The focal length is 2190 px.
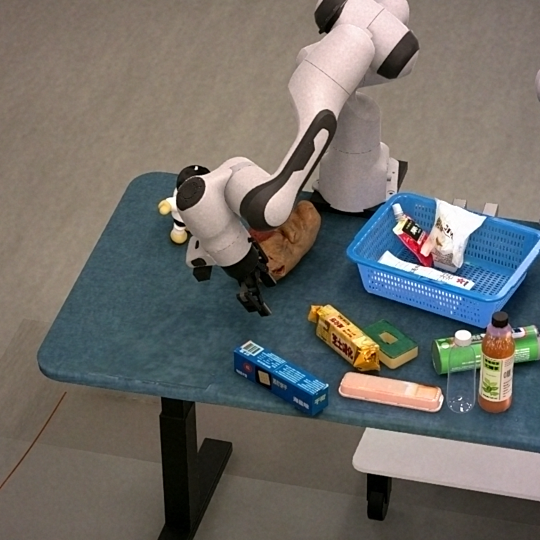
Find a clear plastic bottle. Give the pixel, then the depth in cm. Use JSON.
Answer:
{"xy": [458, 374], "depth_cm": 412.7}

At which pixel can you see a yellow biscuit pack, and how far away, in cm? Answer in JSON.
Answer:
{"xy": [356, 355], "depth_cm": 428.2}

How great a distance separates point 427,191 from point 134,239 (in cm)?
160.7

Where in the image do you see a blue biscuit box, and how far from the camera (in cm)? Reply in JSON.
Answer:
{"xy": [293, 382], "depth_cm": 419.1}

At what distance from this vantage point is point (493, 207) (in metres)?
4.797

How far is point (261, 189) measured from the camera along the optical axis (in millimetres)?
4043

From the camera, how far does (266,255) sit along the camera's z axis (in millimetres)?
4313

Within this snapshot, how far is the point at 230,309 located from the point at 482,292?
517mm

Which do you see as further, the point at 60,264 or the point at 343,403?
the point at 60,264

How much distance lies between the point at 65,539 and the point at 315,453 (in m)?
0.641

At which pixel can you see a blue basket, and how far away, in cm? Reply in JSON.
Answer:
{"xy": [493, 305], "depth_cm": 434.2}

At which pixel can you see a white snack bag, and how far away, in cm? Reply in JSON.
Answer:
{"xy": [447, 234], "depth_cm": 449.3}

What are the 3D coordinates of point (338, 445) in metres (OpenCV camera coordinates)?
(0.164, 0.419, 5.241)

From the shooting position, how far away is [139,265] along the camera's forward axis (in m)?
4.586

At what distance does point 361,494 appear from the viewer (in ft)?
16.737

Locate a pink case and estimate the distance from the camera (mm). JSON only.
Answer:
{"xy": [416, 398], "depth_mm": 4193}

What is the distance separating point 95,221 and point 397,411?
1.975 meters

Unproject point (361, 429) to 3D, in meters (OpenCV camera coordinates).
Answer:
(0.219, 0.384, 5.287)

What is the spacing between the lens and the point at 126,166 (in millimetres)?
6205

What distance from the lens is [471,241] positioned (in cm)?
455.3

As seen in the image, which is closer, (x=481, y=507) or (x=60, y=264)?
(x=481, y=507)

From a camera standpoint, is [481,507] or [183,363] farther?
[481,507]

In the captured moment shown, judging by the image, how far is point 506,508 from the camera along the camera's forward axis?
5.056 metres
